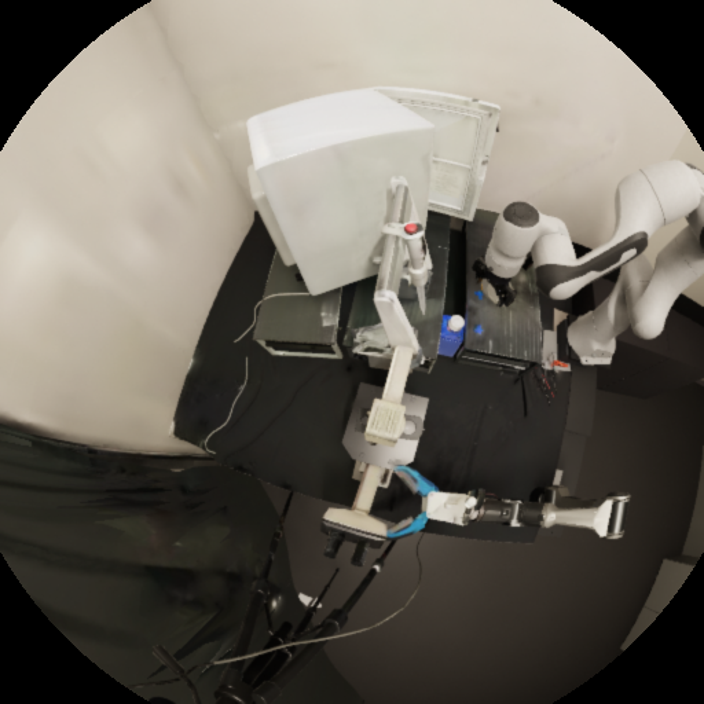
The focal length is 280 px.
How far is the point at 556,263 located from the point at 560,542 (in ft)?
5.902

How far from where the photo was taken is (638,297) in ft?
1.355

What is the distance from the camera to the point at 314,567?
1290 millimetres

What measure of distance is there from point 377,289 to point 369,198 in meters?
0.271

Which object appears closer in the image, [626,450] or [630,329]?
[630,329]

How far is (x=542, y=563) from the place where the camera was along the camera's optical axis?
108.7 centimetres

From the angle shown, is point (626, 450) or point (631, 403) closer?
point (626, 450)

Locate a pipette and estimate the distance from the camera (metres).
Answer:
(418, 248), 0.424 metres

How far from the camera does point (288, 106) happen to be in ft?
1.639

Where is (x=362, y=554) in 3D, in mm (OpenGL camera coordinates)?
(19, -375, -421)

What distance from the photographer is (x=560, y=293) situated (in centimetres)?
41.5

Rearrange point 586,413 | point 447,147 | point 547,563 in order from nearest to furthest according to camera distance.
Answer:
1. point 447,147
2. point 586,413
3. point 547,563

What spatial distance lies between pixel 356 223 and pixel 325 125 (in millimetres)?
231

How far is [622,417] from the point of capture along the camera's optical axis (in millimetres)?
1286

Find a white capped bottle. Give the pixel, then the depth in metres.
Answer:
(448, 338), 0.755 metres

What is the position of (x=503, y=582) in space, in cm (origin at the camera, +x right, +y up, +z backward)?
(91.7, -139.0, -109.4)

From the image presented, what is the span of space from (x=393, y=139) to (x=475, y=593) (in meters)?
2.062

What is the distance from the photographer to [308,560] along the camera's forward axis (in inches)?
51.52

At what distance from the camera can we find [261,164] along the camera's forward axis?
0.387m

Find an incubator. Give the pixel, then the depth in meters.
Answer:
(437,145), 0.617 meters
